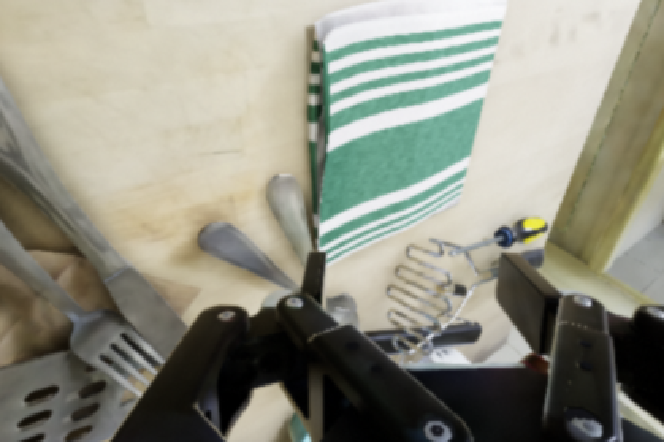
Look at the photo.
> is the green striped towel at x=365, y=165 more right than the gripper fingers
Answer in JSON.
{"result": false}
> Before grasping the point at x=156, y=192, should you move the gripper right? Answer in JSON.
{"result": false}
> How far are the gripper fingertips from the point at x=625, y=7? I need it in m. Answer in JSON.
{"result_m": 0.398}
> What forward advance puts the fingertips level with the green striped towel at x=365, y=165? I need it in m. Answer in JSON.
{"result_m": 0.104}
> Should the gripper go up or down in the onboard camera view so it's aimed squarely at the green striped towel at x=365, y=165? Answer in JSON.
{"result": "up"}
